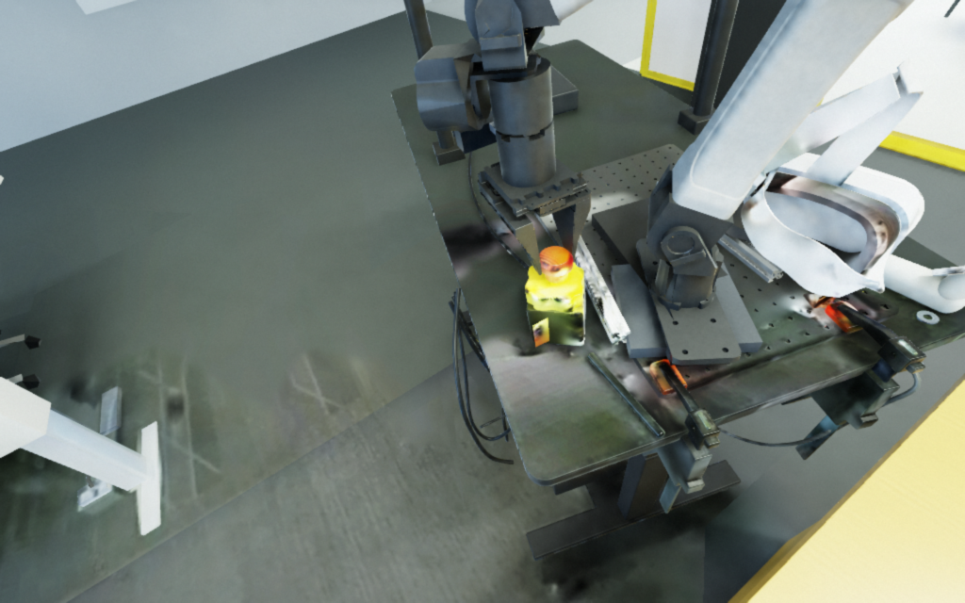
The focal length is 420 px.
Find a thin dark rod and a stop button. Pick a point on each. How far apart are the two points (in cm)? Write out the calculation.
Thin dark rod: at (620, 388), depth ≈ 47.3 cm
Stop button: at (557, 300), depth ≈ 47.3 cm
Offset across the image ≈ 12.3 cm
Depth offset = 47.3 − 47.3 = 0.0 cm
Straight-line distance = √(offset across the image² + depth offset²) = √(12.3² + 0.0²) = 12.3 cm
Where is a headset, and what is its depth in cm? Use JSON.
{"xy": [827, 246], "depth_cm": 51.4}
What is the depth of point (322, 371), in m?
1.832
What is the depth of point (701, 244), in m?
0.401
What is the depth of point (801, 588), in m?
0.343
